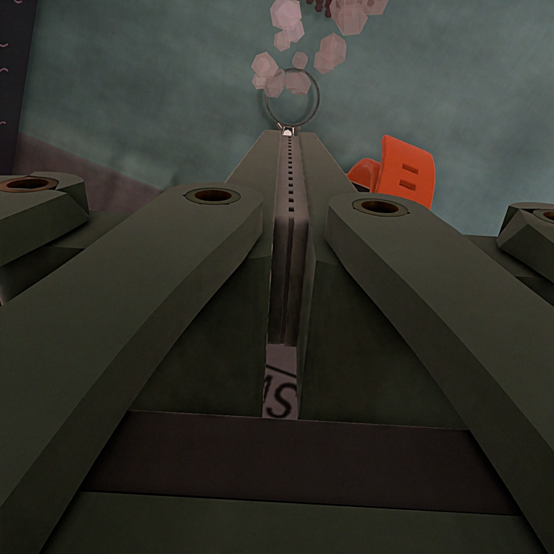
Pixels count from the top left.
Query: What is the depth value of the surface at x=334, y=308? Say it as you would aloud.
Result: Forty-four millimetres
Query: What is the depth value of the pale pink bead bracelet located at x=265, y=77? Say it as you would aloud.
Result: One hundred thirty-six millimetres
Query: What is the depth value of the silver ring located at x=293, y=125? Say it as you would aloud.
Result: One hundred forty-nine millimetres
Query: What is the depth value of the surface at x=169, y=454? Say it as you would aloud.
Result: Twenty-two millimetres
